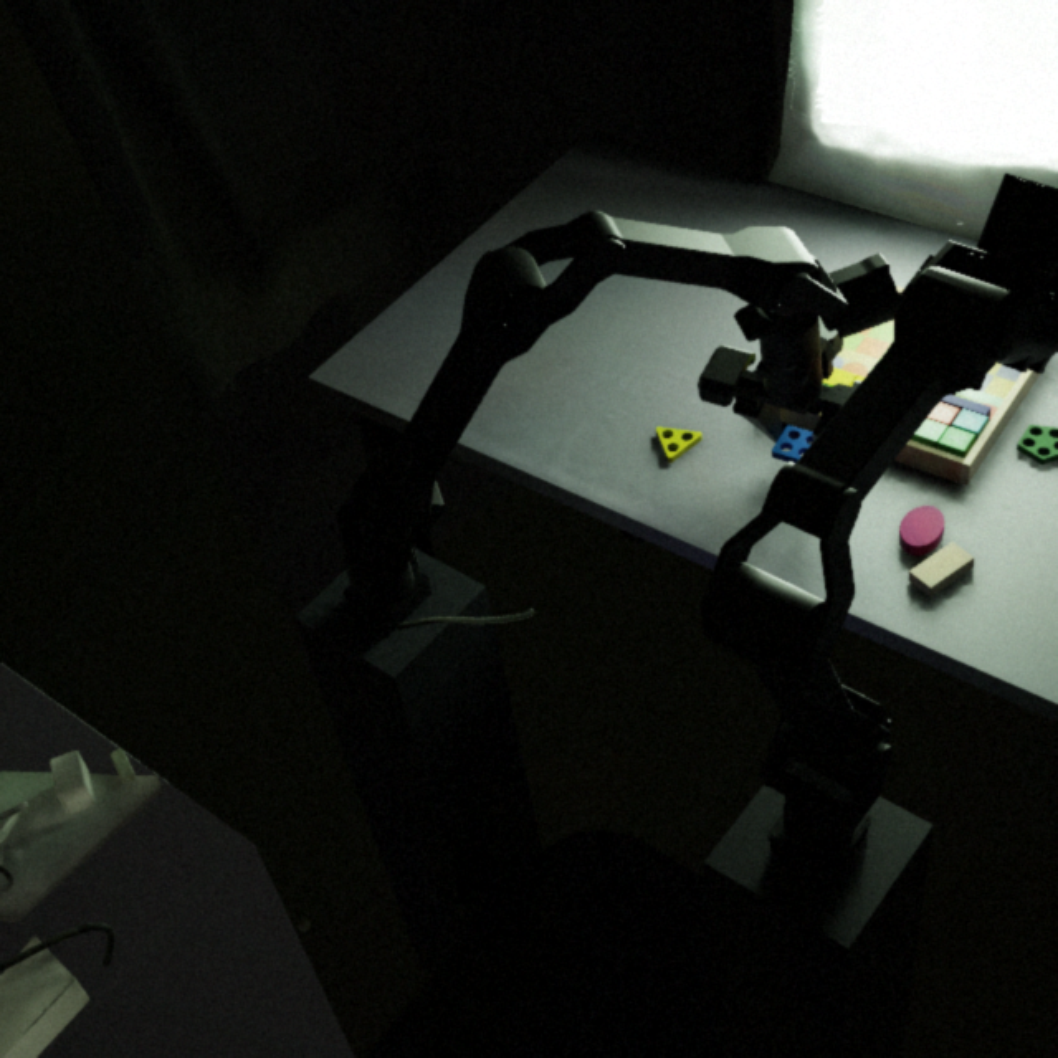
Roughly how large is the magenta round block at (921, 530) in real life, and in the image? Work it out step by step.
Actual span: about 4.3 cm
Endpoints: (899, 530), (943, 530)
Apparent span = 943 - 899 = 44 px
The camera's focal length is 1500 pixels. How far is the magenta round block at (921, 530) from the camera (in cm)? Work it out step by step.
Distance = focal length * actual span / apparent span = 1500 * 4.3 / 44 = 146.6 cm
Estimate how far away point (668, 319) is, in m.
1.780
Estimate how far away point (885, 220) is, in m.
1.862
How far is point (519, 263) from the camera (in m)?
1.284
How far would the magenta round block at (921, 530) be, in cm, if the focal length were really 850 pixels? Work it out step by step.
Distance = focal length * actual span / apparent span = 850 * 4.3 / 44 = 83.1 cm
